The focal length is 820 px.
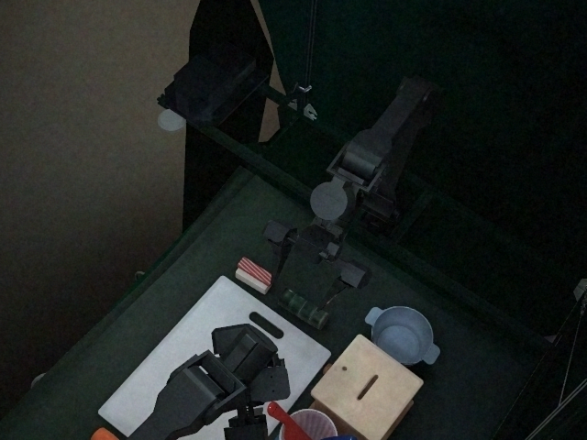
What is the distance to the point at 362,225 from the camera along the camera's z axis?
1.744m

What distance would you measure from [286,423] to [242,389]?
36.2 cm

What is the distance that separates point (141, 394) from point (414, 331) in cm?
54.4

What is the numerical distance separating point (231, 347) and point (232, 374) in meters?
0.039

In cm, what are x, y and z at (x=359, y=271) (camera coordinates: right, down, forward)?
(10.5, 8.2, 129.7)

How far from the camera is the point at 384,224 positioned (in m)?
1.707

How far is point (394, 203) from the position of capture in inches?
63.35

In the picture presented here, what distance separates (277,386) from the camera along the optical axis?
3.872ft

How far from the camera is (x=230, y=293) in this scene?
5.451 ft

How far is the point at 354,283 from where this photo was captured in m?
1.294

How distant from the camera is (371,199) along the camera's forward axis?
5.329ft

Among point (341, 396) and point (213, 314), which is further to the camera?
point (213, 314)

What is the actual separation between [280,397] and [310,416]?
0.295m

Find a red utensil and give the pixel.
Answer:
[277,411]

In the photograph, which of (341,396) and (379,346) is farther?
(379,346)

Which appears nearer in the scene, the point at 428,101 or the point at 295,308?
the point at 428,101

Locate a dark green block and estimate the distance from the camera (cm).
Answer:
[299,307], 162.4 cm

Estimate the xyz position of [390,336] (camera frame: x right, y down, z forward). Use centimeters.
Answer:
(19.2, 23.2, 163.0)

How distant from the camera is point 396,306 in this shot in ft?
5.262

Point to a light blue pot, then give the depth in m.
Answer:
(393, 324), 1.639 m
